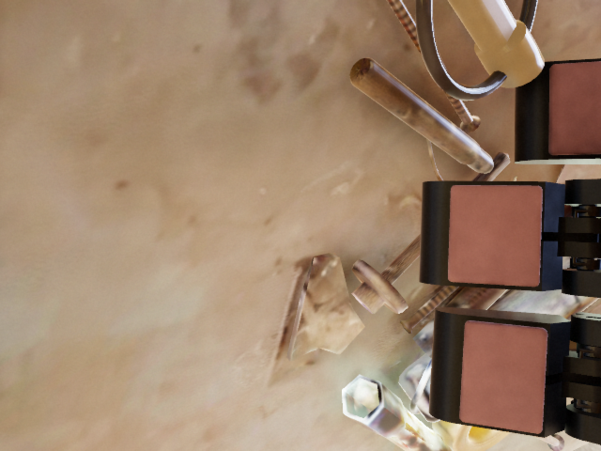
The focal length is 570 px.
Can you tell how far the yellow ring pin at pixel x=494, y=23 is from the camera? ~13.6 centimetres
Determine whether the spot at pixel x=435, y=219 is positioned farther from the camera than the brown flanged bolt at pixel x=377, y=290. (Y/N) N
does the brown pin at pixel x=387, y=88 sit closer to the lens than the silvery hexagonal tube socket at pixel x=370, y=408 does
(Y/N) Y
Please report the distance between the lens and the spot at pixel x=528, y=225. ~13.2 centimetres
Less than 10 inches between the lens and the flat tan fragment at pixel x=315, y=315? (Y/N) Y
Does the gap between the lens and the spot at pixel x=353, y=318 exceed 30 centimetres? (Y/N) N
